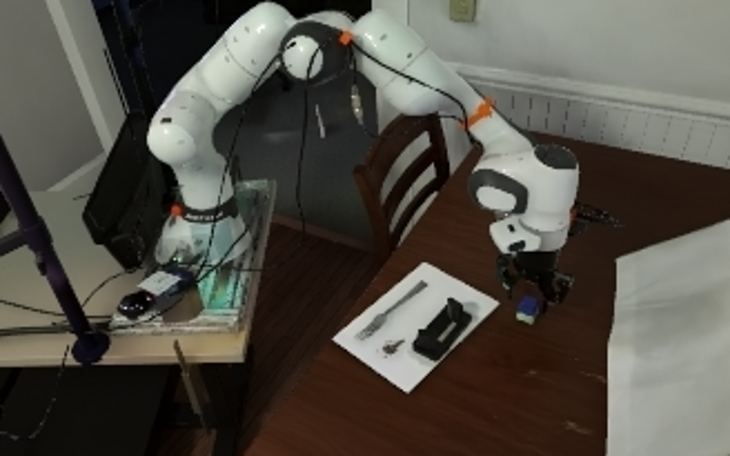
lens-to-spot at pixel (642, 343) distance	1.06 m
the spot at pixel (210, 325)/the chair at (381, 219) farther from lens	The chair at (381, 219)
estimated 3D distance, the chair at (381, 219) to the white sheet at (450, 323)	0.32 m
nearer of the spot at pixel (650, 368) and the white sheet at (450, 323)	The spot at pixel (650, 368)
